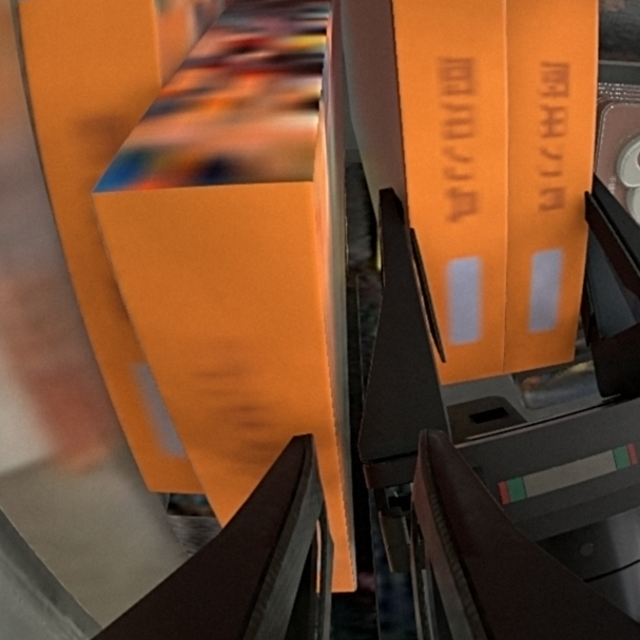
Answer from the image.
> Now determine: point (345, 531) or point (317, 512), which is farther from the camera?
point (345, 531)
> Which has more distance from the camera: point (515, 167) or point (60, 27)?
point (515, 167)
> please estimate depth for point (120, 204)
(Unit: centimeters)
7
